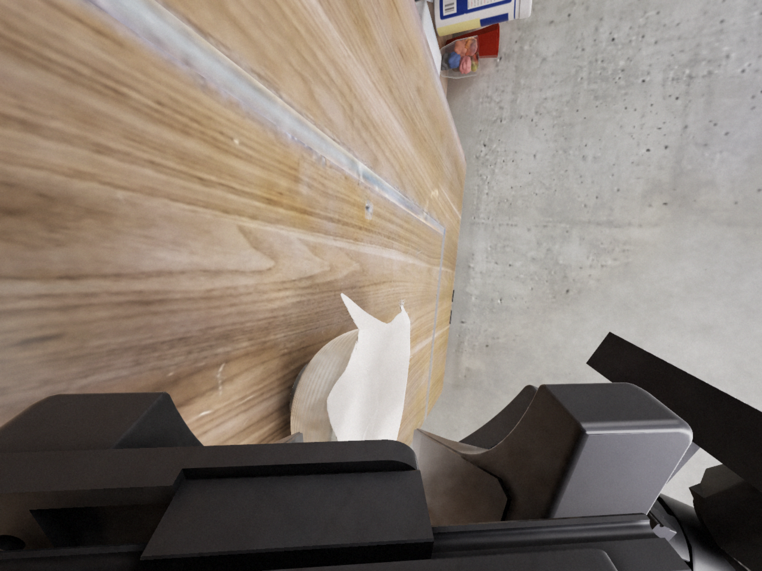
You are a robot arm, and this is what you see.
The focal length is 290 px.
For the TCP to reach the surface at (260, 59), what translation is needed in the TCP frame? Reply in plain English.

It needs 2.2 in to the left, 7.4 in up and 4.6 in forward.

Determine whether the surface at (391, 426) or the white cloth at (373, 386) is closer to the gripper's fingertip. Reply in plain English.

That would be the white cloth.

i need the depth for the surface at (81, 40)
Reply in plain English.

Roughly 4.2 in from the viewpoint.

Say whether the arm needs to shift left or right to align with the surface at (81, 40). Reply in plain English.

The answer is left.

Up or down, in the image from the gripper's camera, to point the fingers at the surface at (81, 40)? Reply in plain English.

Move the hand up.

